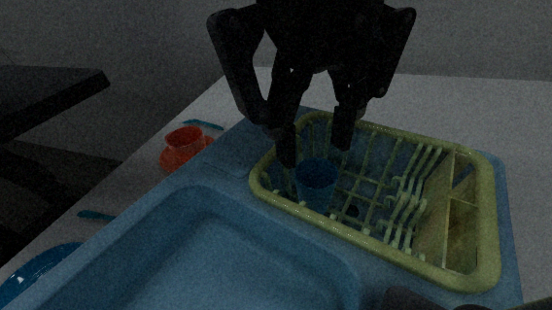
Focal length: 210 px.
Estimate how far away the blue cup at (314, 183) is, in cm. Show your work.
Actual span ≈ 3.7 cm
Opposite edges: (294, 176), (334, 190)
Span in the image = √((334 − 294)² + (190 − 176)²) = 42 px
Distance = focal length × actual span / span in the image = 210 × 3.7 / 42 = 18.5 cm
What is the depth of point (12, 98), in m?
0.31
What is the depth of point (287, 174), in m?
0.22
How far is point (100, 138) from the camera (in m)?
1.26
